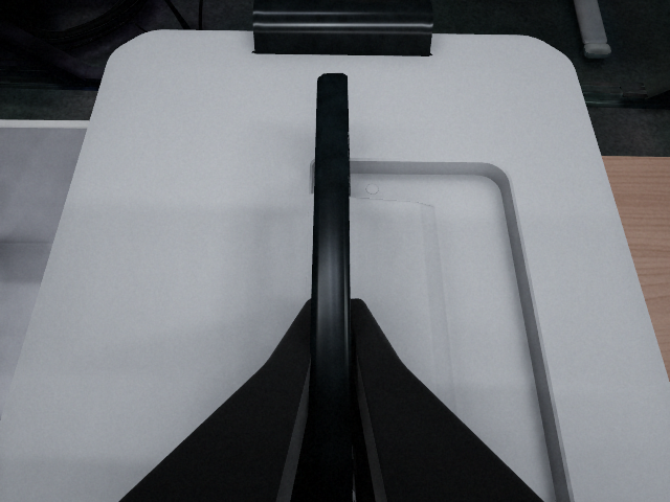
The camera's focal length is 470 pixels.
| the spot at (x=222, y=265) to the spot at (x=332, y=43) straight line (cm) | 9 |
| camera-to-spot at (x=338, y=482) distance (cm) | 7 |
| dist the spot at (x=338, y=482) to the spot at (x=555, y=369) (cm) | 8 |
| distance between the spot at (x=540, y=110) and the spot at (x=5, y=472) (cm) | 19 |
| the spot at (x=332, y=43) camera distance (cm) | 17 |
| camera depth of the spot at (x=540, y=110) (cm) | 16 |
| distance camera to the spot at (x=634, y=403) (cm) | 12 |
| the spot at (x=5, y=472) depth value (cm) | 11 |
